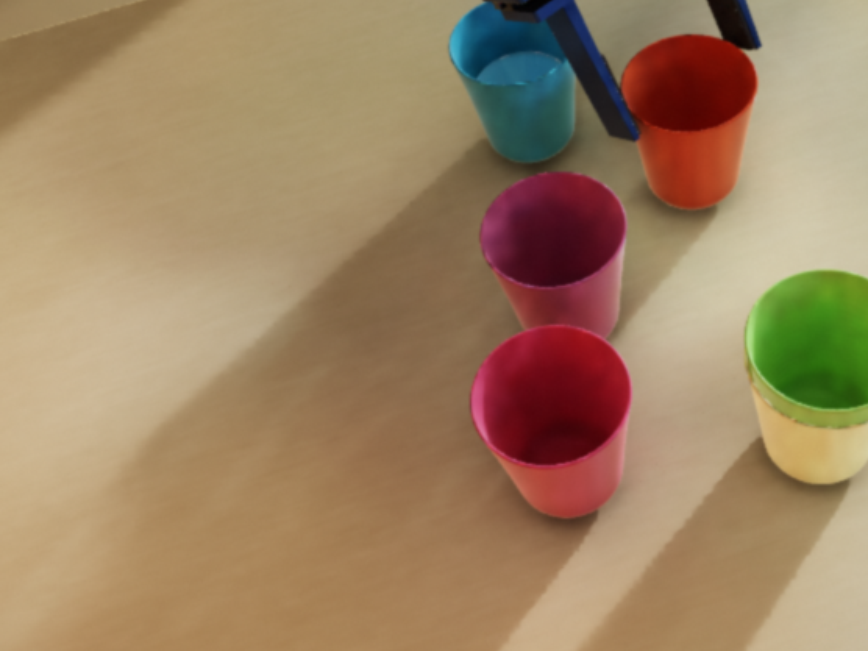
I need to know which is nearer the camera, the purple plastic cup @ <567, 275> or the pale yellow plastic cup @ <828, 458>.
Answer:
The pale yellow plastic cup.
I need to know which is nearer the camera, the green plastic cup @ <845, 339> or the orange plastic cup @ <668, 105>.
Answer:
The green plastic cup.
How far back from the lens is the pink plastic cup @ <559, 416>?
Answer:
63.3 cm.
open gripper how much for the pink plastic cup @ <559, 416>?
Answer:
7.6 cm.
